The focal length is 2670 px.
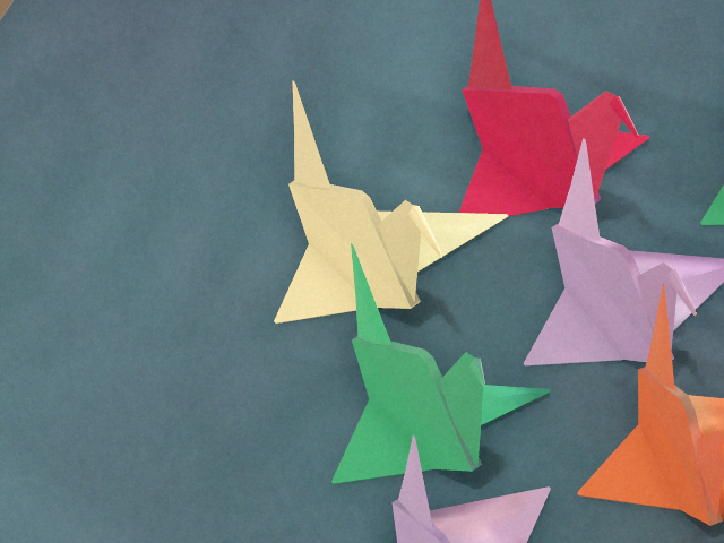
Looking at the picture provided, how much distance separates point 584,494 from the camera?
0.545 m

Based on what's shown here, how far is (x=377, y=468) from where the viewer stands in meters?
0.549

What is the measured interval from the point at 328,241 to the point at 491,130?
45 mm

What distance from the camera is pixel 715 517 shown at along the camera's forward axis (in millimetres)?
534

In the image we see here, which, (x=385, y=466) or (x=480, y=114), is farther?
(x=480, y=114)

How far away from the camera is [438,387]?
528mm

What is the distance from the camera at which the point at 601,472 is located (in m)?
0.548

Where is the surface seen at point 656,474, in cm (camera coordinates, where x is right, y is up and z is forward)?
(6.1, -4.2, 54.8)

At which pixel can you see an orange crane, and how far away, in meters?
(716,463), 0.516 meters

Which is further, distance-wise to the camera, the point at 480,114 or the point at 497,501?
the point at 480,114

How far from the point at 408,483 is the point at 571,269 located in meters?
0.073

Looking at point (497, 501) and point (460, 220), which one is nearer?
point (497, 501)

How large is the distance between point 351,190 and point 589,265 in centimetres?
5.3

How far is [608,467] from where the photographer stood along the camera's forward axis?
1.799 feet

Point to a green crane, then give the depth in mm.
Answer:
[430, 403], 536 mm

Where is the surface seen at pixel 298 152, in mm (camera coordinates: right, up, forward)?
(-13, 25, 561)

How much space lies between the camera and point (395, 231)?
0.542 meters

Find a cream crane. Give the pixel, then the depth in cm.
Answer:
(320,268), 57.4 cm

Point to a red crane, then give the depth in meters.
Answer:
(501,180), 0.586 meters

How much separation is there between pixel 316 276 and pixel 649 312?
0.075m

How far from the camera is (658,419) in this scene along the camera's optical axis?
1.793 ft

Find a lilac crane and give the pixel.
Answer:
(610, 322)
